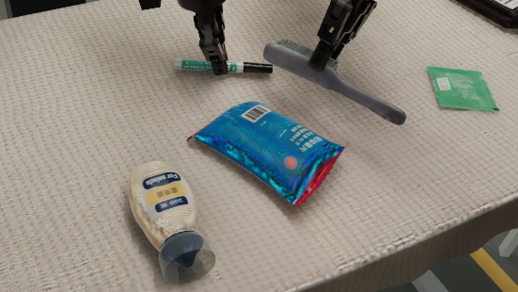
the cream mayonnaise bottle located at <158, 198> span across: 2.8 inches.
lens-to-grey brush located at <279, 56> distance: 31.8 inches.
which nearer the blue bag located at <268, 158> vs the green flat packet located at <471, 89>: The blue bag.
